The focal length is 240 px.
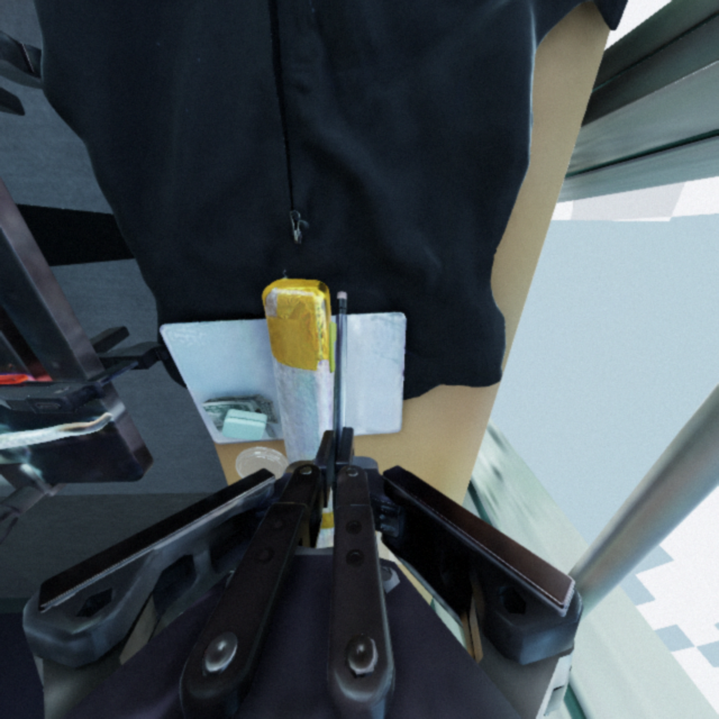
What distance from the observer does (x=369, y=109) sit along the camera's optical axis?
0.724 feet

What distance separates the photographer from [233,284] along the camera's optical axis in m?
0.285

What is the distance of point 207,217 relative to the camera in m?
0.249

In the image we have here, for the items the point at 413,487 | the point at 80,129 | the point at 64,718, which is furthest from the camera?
the point at 80,129

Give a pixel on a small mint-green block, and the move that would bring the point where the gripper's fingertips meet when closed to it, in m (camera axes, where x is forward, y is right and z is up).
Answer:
(246, 428), offset (0.190, -0.144, -0.044)

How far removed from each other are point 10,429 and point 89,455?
80mm

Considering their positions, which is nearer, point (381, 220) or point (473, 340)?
point (381, 220)

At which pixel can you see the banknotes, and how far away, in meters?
(216, 406), 0.332 meters

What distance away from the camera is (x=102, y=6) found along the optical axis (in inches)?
6.96

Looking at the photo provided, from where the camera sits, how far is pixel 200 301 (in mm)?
288

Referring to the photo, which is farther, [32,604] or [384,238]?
[384,238]

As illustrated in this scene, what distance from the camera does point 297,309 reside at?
0.759 feet

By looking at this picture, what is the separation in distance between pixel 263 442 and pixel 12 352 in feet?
0.942

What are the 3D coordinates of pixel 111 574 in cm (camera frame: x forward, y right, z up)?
(6.0, -6.2, -5.4)

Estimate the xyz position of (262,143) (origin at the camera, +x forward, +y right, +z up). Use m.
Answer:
(0.232, -0.093, 0.207)

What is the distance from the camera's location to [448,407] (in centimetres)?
39.1

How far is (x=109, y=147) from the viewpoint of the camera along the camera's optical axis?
8.26 inches

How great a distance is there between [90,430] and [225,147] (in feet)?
1.040

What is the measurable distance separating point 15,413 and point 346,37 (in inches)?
19.66
